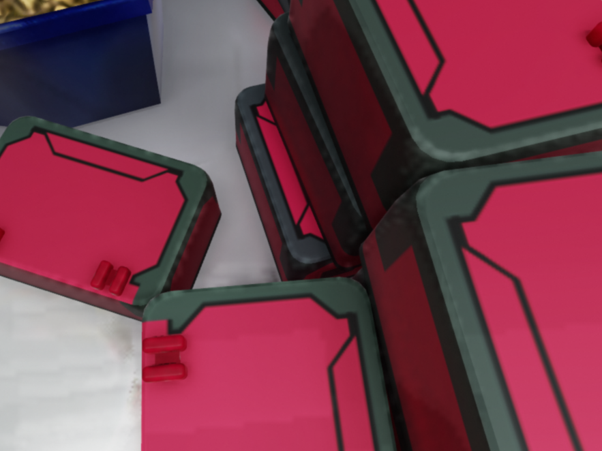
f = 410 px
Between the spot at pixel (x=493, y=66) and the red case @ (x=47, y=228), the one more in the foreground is the spot at pixel (x=493, y=66).
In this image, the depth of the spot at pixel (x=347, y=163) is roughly 0.142 meters.
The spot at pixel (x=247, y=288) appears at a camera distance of 0.125 meters.
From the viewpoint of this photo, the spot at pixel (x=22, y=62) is 0.184 meters away.
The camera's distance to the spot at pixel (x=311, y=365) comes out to 0.117 meters.
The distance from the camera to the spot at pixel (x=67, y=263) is 0.166 meters.
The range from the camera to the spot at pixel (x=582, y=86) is 0.111 meters.
